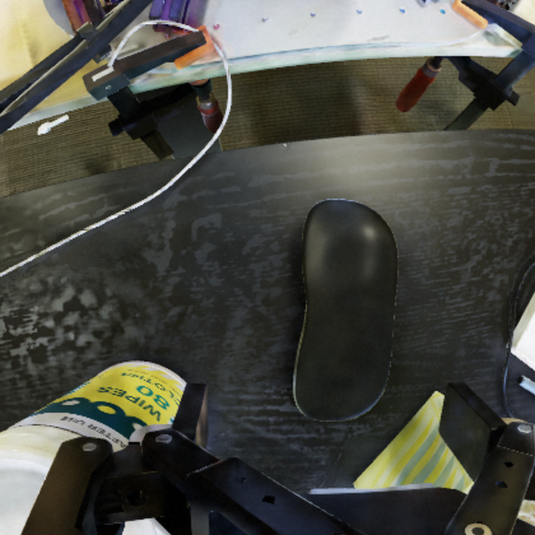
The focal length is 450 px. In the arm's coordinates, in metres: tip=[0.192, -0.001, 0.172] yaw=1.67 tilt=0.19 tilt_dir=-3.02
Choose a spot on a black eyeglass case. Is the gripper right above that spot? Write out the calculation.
Black eyeglass case: at (357, 245)
Spot straight below the gripper: (286, 336)
Offset right in the image ≈ 0.046 m
Offset up in the image ≈ 0.071 m
Image right, in the arm's axes = (cos(yaw), sin(yaw)) = (cos(1.67), sin(1.67)) = (-0.099, 0.995)
Image up, in the arm's axes = (-sin(yaw), cos(yaw)) = (-0.995, -0.099)
Move = offset right · image right + offset up · image up = 0.046 · (-0.099, 0.995) + 0.071 · (-0.995, -0.099) = (-0.075, 0.039) m
Goal = tip + move = (0.192, -0.001) + (-0.075, 0.039) = (0.117, 0.038) m
Distance to move = √((-0.075)² + 0.039²) = 0.085 m
Lined up (within 0.02 m)? 0.085 ≥ 0.02, so no
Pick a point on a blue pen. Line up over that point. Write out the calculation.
Blue pen: at (521, 380)
Spot straight below the gripper: (286, 336)
Offset right in the image ≈ 0.218 m
Offset up in the image ≈ -0.040 m
Image right, in the arm's axes = (cos(yaw), sin(yaw)) = (cos(1.67), sin(1.67)) = (-0.099, 0.995)
Image up, in the arm's axes = (-sin(yaw), cos(yaw)) = (-0.995, -0.099)
Move = offset right · image right + offset up · image up = 0.218 · (-0.099, 0.995) + (-0.040) · (-0.995, -0.099) = (0.018, 0.221) m
Goal = tip + move = (0.192, -0.001) + (0.018, 0.221) = (0.210, 0.220) m
Distance to move = √(0.018² + 0.221²) = 0.222 m
Already lined up (within 0.02 m)? 0.222 ≥ 0.02, so no
